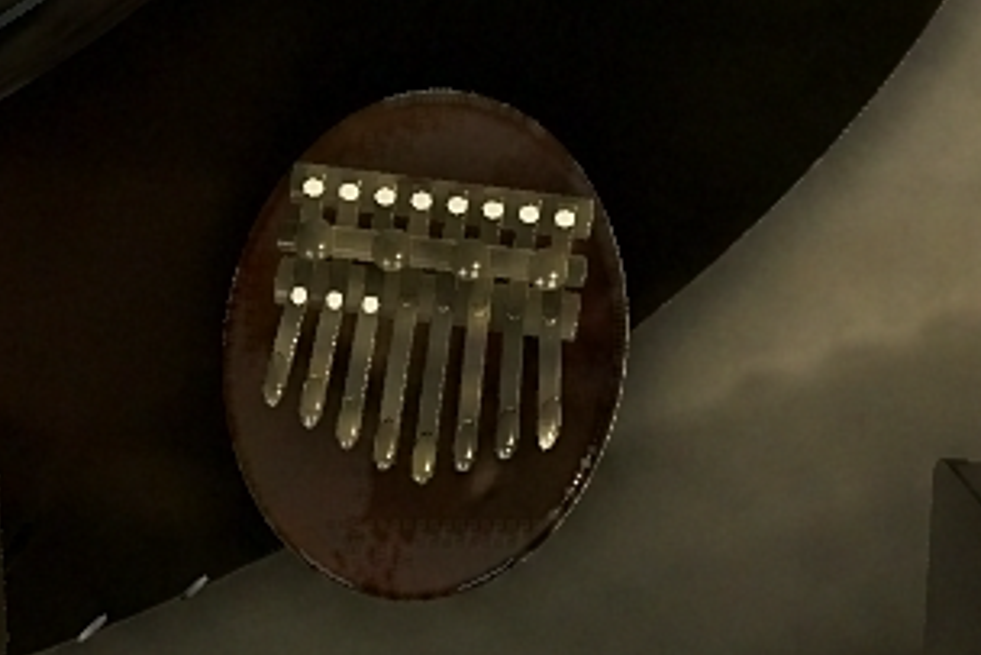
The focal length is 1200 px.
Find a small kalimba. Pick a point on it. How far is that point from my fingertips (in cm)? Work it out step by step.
Where the fingertips would meet: pixel (468, 495), depth ~ 12.3 cm
Small kalimba: pixel (440, 253), depth ~ 15.6 cm
Ahead = object depth - fingertip depth = 15.6 - 12.3 = 3.3 cm
Right of the fingertips ~ -0.6 cm
Down from the fingertips ~ -2.2 cm
Distance = sqrt(ahead**2 + right**2 + down**2) = sqrt(3.3**2 + (-0.6)**2 + (-2.2)**2) = 4.0 cm
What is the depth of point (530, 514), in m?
0.168
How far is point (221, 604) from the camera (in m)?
0.192
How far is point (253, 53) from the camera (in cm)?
18.1
